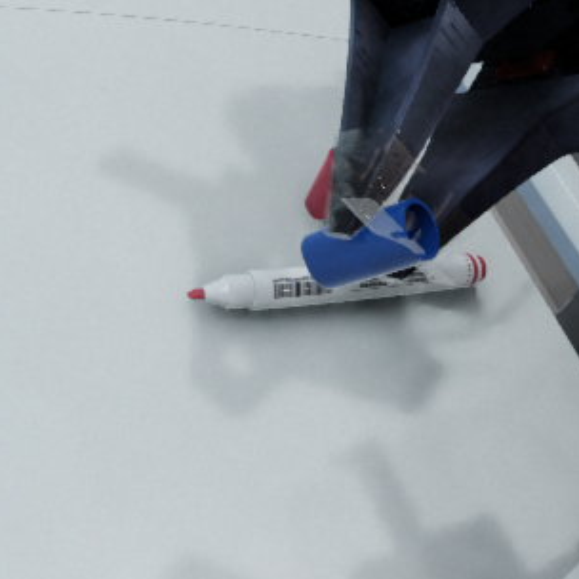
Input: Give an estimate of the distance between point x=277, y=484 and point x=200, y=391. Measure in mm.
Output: 40
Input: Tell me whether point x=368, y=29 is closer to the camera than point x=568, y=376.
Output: yes
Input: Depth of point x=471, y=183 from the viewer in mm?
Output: 151
